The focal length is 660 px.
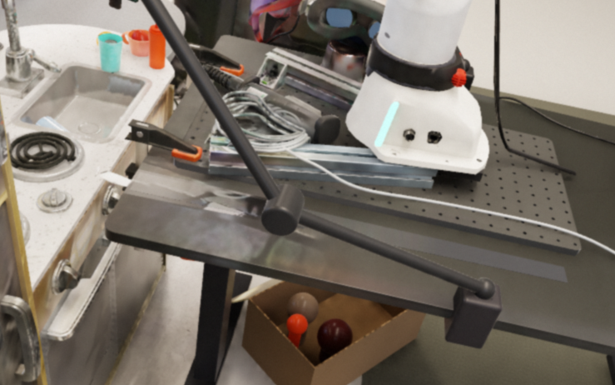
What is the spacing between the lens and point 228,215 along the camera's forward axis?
0.888 metres

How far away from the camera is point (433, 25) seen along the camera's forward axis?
0.863 m

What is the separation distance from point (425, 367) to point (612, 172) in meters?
0.707

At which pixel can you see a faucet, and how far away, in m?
(11,9), 1.199 m

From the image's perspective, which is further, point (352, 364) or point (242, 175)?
point (352, 364)

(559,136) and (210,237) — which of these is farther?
(559,136)

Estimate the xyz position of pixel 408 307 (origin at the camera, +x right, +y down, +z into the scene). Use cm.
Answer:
(12.7, 14.5, 82.8)

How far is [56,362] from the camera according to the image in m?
1.093

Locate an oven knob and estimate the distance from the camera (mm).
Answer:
(65, 277), 1005 mm

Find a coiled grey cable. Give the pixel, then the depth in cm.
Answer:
[298,137], 95.4 cm

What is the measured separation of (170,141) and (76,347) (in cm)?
47.2

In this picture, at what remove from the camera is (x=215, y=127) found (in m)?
0.979

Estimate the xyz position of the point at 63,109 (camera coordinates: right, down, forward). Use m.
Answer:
(-0.495, -0.168, 1.371)

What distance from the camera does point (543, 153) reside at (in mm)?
1129

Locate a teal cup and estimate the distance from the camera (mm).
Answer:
[107, 55], 1356 mm

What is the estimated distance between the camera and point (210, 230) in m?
0.859

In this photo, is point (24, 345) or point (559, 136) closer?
point (24, 345)

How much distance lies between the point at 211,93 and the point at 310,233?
29.8 centimetres

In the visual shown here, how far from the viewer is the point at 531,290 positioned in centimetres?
87.0

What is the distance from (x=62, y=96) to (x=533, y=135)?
3.021ft

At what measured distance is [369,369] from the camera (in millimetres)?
1585
